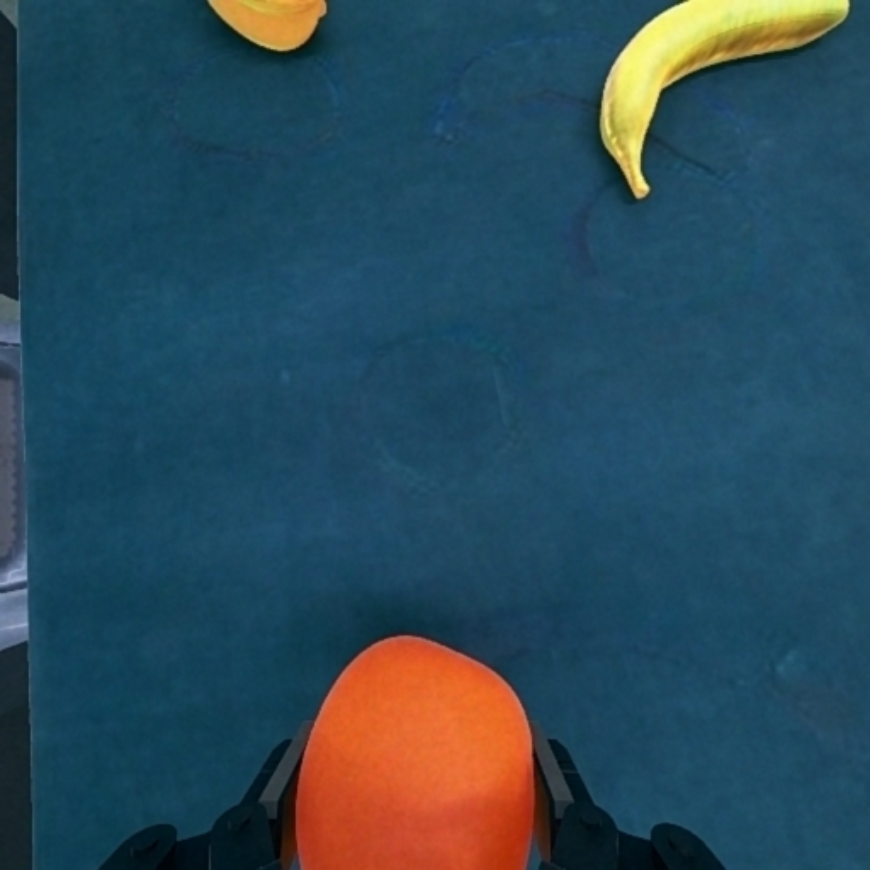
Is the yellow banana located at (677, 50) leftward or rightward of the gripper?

Right

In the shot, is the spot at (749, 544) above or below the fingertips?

Above

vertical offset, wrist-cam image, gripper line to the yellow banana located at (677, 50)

0.347 metres up

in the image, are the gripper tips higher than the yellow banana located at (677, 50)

No

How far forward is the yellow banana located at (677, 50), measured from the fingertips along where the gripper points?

0.038 metres

